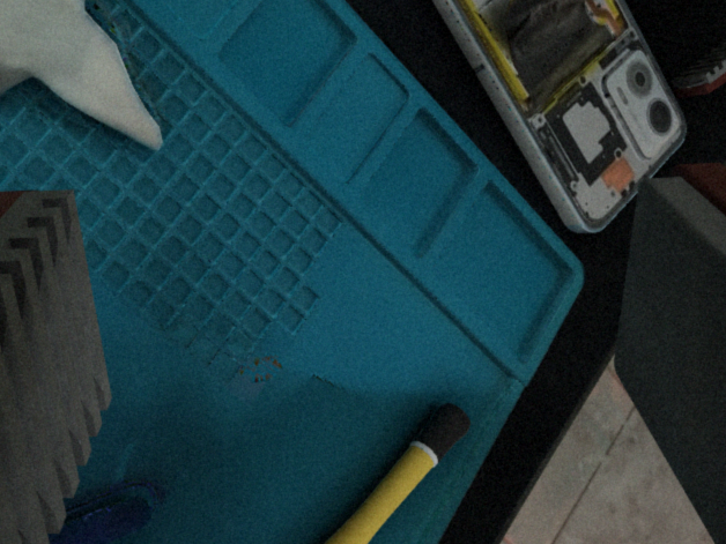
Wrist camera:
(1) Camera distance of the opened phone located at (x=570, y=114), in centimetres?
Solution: 31.7 centimetres
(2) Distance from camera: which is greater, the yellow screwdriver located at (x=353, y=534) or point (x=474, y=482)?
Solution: point (x=474, y=482)
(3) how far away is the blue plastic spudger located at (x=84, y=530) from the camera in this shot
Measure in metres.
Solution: 0.212 metres
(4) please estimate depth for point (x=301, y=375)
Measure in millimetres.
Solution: 256 millimetres
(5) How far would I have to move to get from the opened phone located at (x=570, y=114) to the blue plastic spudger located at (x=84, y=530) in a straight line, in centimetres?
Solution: 21.6 centimetres
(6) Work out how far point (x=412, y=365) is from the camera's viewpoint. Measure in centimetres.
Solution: 27.8 centimetres
